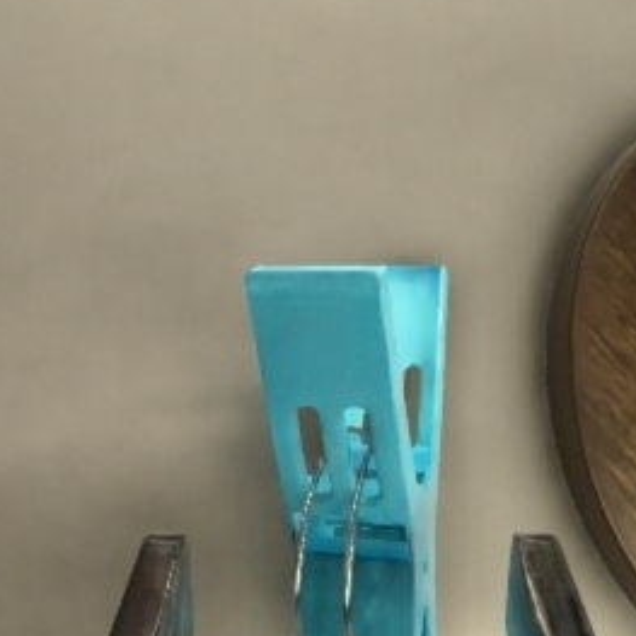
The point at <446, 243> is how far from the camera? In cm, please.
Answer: Depth: 20.9 centimeters.
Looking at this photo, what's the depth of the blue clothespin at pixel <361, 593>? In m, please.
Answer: Approximately 0.153 meters.
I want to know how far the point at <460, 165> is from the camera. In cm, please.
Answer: I'd say 21.3 centimeters.
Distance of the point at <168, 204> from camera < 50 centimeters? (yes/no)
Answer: yes
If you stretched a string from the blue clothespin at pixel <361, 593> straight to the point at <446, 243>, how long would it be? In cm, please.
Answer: Somewhere around 9.3 centimeters.
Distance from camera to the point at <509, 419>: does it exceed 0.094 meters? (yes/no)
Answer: yes
